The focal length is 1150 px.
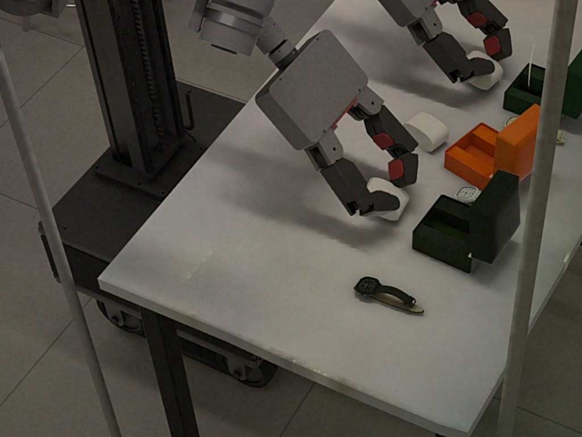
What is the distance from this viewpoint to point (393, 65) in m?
2.157

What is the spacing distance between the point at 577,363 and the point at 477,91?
789 mm

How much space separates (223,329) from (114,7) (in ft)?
2.205

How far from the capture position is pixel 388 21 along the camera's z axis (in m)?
2.249

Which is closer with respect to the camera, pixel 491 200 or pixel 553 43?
pixel 553 43

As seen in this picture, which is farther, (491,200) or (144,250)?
(144,250)

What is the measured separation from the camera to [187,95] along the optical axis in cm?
240.4

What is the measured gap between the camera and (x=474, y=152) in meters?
1.981

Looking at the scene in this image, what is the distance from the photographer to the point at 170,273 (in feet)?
6.040

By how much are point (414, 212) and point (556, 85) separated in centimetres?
88.7

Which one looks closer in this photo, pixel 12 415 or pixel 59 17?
pixel 12 415

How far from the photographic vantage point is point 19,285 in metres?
2.818

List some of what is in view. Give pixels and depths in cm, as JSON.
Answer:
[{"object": "black wristwatch", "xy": [406, 301], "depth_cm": 174.6}]

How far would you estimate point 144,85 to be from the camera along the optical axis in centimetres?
232.3

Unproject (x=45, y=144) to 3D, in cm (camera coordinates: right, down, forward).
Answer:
(-67.7, -20.3, 315.8)

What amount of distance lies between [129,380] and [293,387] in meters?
0.374

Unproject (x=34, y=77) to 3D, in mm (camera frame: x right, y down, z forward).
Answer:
(-752, -414, 3359)

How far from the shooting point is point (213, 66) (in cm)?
334.3
